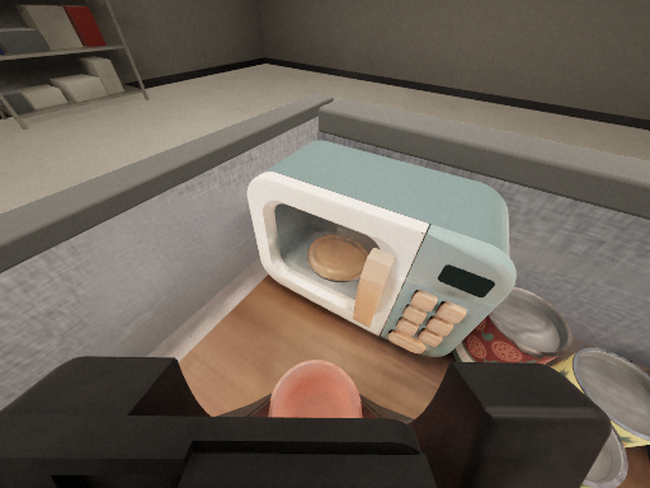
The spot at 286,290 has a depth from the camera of 304 millimetres.
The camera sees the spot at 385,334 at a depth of 256 millimetres.
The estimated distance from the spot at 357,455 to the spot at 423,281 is 169 millimetres.
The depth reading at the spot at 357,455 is 30 millimetres.
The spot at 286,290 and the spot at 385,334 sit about 126 millimetres from each other.
